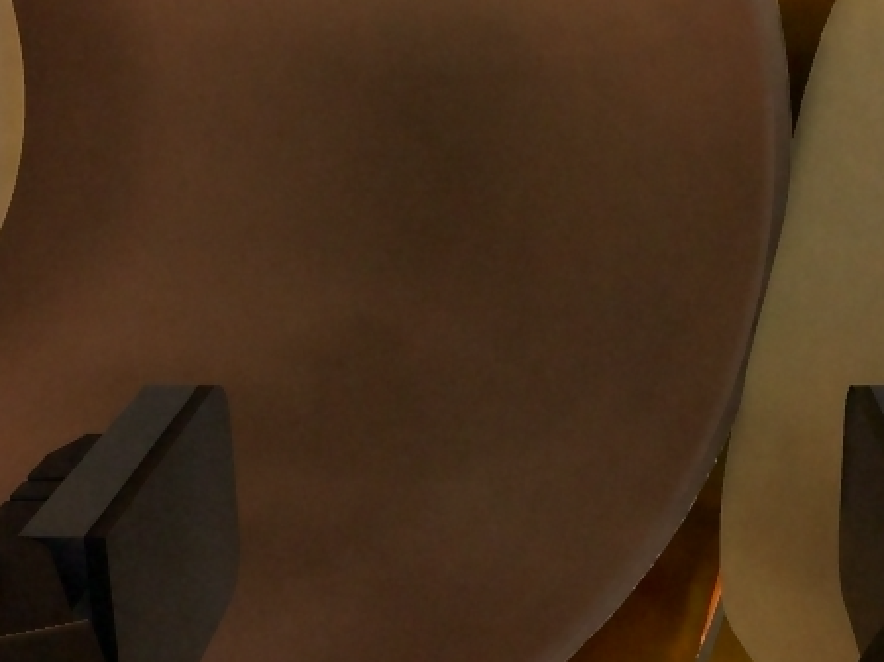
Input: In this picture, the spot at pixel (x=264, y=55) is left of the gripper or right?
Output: left
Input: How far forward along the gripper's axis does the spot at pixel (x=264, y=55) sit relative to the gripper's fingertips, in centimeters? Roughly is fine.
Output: approx. 8cm
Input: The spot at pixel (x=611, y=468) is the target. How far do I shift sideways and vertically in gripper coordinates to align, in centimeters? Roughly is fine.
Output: right by 1cm, down by 3cm
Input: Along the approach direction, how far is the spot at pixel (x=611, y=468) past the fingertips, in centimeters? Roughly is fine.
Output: approx. 8cm
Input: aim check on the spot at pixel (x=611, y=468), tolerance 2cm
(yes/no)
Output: no
